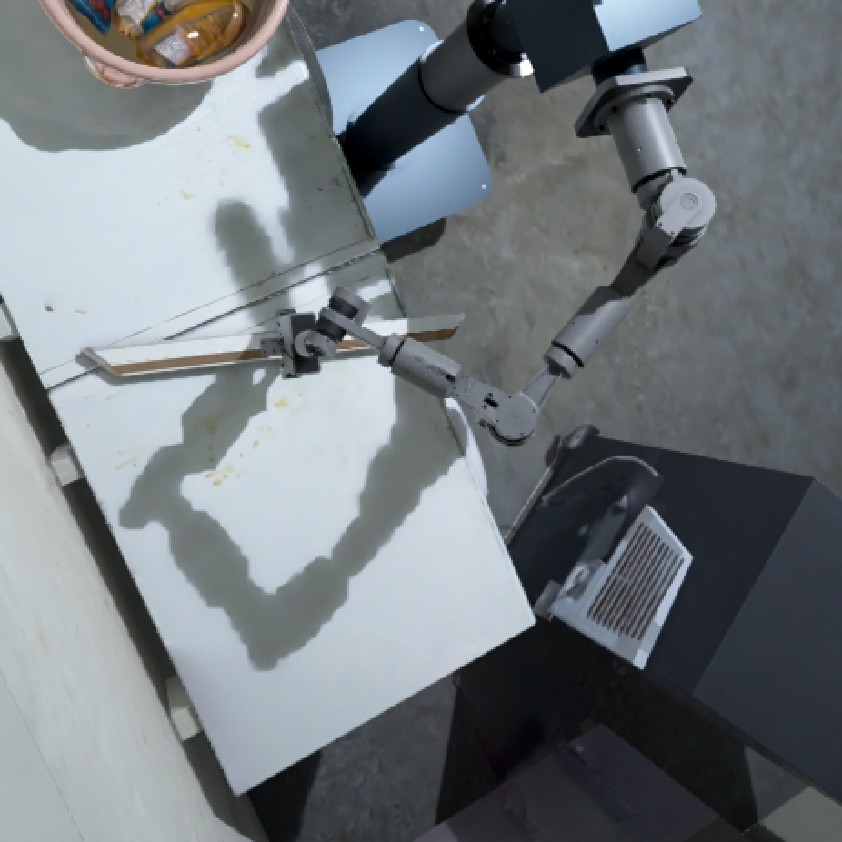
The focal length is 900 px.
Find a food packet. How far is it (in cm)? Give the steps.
Pixel: (228, 17)
Opposite edges: (142, 59), (247, 6)
Span in the image = √((247 − 142)² + (59 − 6)²) = 118 px
Real span ≈ 20.1 cm
Depth = focal length × real span / span in the image = 900 × 20.1 / 118 = 153.3 cm
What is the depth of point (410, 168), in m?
2.43
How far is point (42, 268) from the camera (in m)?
1.50
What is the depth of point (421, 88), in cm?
184.6
